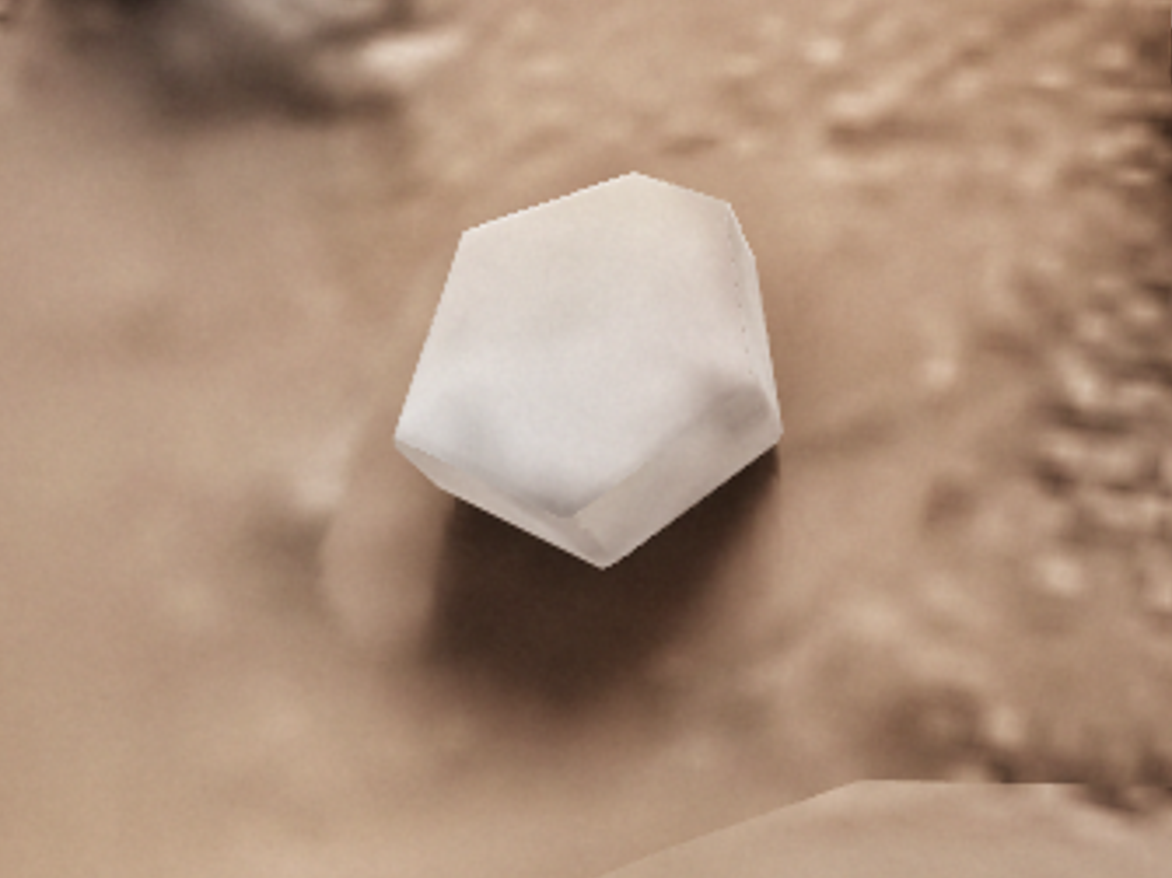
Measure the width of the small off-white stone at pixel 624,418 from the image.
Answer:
Around 1.7 in, I'd say.
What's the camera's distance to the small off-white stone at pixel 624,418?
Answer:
6.4 in, roughly.
